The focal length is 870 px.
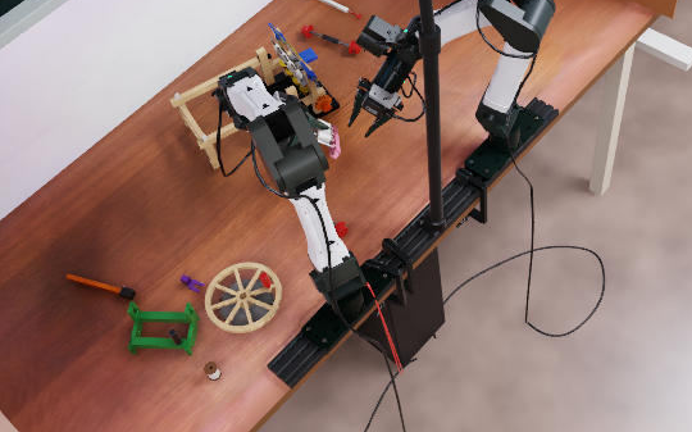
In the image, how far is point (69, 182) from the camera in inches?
78.36

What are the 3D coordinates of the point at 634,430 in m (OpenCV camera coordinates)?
(0.742, 0.550, 2.230)

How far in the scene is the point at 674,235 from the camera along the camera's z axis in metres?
2.526

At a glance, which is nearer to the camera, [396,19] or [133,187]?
[133,187]

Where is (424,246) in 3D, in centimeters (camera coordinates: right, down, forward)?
(15.7, 6.1, 174.2)

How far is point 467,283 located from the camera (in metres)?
2.534

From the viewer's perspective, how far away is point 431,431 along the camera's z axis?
2307mm

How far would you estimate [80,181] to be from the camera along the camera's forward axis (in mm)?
1988

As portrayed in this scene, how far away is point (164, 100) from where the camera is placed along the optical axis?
209.2 centimetres

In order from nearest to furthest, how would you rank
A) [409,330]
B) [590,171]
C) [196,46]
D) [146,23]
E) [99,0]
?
[99,0], [146,23], [196,46], [409,330], [590,171]

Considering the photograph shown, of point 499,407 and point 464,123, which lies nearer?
point 464,123

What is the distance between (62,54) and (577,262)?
1.512 meters

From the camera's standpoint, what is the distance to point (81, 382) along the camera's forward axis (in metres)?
1.704

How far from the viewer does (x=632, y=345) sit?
235.8 cm

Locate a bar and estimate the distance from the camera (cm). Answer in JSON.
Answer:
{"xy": [131, 294], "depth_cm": 178.1}

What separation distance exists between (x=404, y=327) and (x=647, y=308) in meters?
0.706

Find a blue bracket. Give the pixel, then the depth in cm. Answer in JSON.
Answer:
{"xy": [308, 55], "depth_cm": 193.5}

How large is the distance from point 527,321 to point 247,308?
1.031 m

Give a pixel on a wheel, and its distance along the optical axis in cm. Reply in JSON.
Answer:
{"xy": [241, 300], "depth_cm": 170.3}

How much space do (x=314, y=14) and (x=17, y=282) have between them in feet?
3.106
